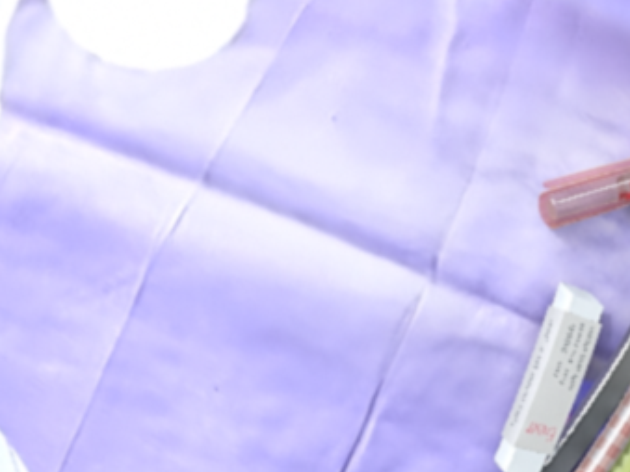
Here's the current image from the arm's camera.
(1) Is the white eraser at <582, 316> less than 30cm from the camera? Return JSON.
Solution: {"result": true}
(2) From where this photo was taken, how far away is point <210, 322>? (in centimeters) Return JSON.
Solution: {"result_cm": 14.4}
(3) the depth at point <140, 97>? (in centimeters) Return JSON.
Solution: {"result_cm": 14.1}
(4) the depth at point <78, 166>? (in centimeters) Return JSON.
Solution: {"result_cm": 14.0}
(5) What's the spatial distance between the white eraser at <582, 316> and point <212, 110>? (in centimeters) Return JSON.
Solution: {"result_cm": 12.1}
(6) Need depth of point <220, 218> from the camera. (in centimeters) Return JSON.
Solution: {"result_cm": 14.3}
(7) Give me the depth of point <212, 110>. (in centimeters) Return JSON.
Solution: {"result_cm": 14.2}
